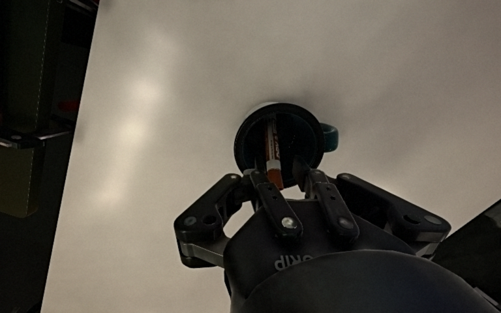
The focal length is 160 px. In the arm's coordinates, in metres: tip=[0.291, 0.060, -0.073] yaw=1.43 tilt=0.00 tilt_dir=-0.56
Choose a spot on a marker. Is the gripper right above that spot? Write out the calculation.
Marker: at (273, 149)
Going straight down, the gripper lands at: (273, 155)
Offset right in the picture ≈ -0.001 m
Offset up in the picture ≈ 0.006 m
Picture right, in the arm's axes = (cos(yaw), sin(yaw)) = (cos(1.43), sin(1.43)) = (0.140, 0.990)
Picture up, in the arm's axes = (-sin(yaw), cos(yaw)) = (-0.990, 0.140)
Move = offset right · picture right + offset up · picture up = -0.001 · (0.140, 0.990) + 0.006 · (-0.990, 0.140) = (-0.006, 0.000) m
New position = tip + move = (0.291, 0.060) + (-0.006, 0.000) = (0.285, 0.060) m
Distance to move = √((-0.006)² + 0.000²) = 0.006 m
Lined up (within 0.02 m)? 0.006 < 0.02, so yes
